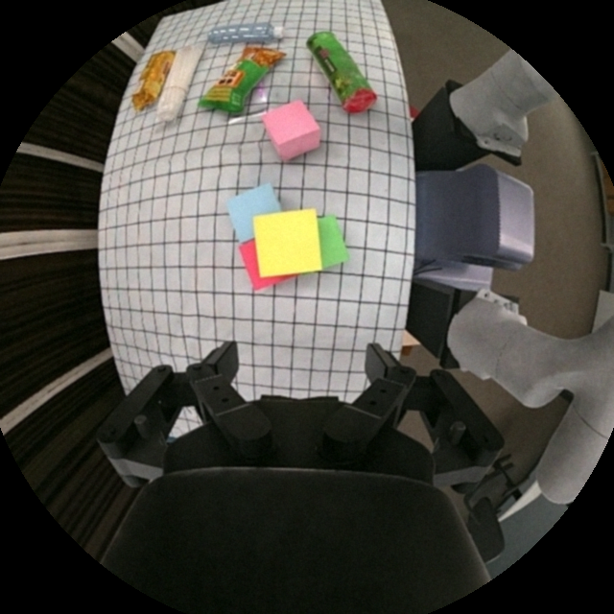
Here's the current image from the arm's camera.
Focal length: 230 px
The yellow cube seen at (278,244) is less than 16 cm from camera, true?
nope
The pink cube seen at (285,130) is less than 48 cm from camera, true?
yep
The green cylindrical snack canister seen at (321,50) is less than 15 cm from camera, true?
nope
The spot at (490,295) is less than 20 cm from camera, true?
nope
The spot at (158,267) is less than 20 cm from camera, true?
nope
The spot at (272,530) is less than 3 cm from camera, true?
yep
